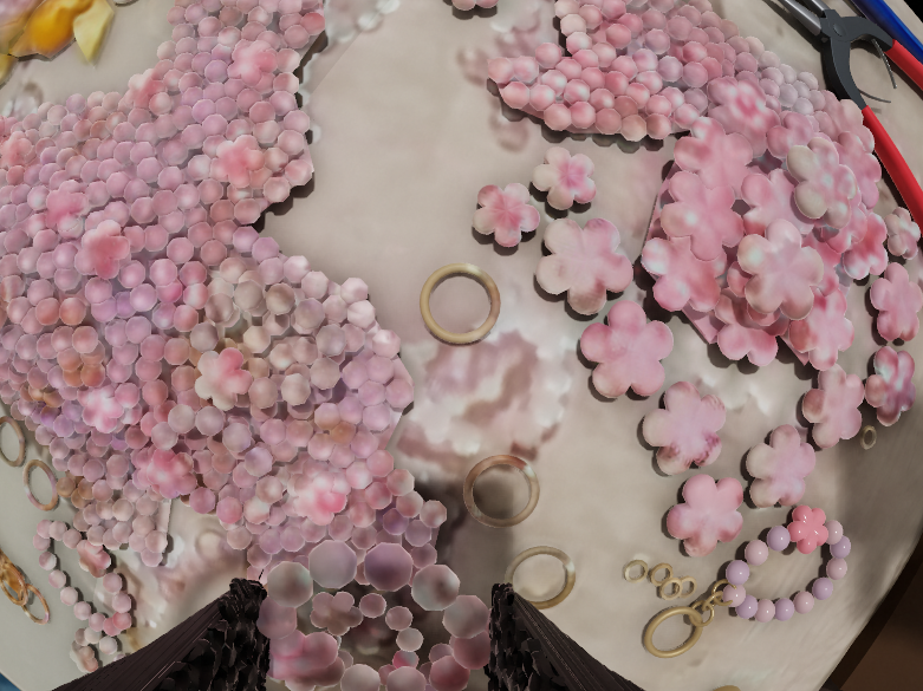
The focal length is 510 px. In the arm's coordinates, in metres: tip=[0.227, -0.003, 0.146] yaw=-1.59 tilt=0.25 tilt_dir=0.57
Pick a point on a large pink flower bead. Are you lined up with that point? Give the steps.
Large pink flower bead: pixel (565, 269)
Where the gripper would land: (410, 515)
Offset right in the picture ≈ 0.041 m
Offset up in the picture ≈ 0.072 m
Picture right, in the arm's axes = (cos(yaw), sin(yaw)) = (cos(-1.59), sin(-1.59)) = (-0.019, -1.000)
Picture up, in the arm's axes = (-sin(yaw), cos(yaw)) = (1.000, -0.019)
Move = offset right × picture right + offset up × picture up = 0.041 × (-0.019, -1.000) + 0.072 × (1.000, -0.019) = (0.071, -0.042) m
Target = tip + move = (0.227, -0.003) + (0.071, -0.042) = (0.298, -0.045) m
Distance to move = √(0.071² + (-0.042)²) = 0.082 m
Lined up (within 0.02 m)? 0.082 ≥ 0.02, so no
